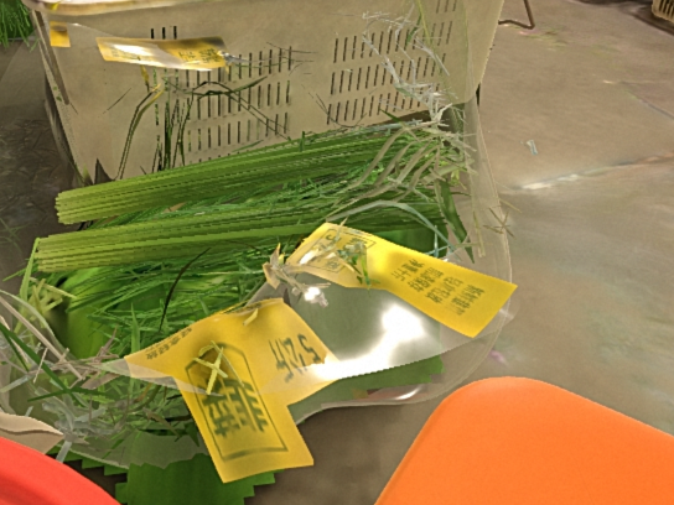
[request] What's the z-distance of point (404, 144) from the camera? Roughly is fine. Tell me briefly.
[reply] The depth is 73 cm.
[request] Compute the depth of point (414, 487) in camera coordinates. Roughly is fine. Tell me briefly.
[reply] 38 cm.
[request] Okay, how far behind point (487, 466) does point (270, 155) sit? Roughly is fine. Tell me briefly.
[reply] 32 cm more distance.
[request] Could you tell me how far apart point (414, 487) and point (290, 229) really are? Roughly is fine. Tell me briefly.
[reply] About 29 cm apart.
